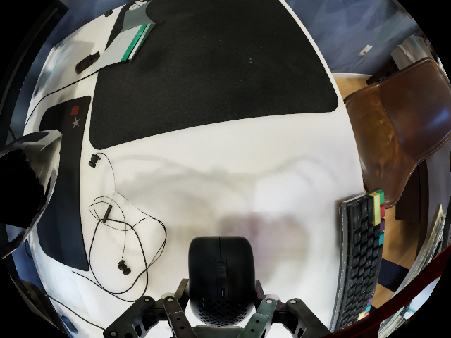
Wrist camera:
Side of the black wired earphones at [107, 212] with respect to the end effector: left or right?

left

Tell me the sideways distance I'd have to cover to line up with the black keyboard at [368, 223].

right: 21.0cm

How far should the fingers shift up or down, in the wrist frame, to be in line with the black wired earphones at [107, 212]?

up: 6.8cm

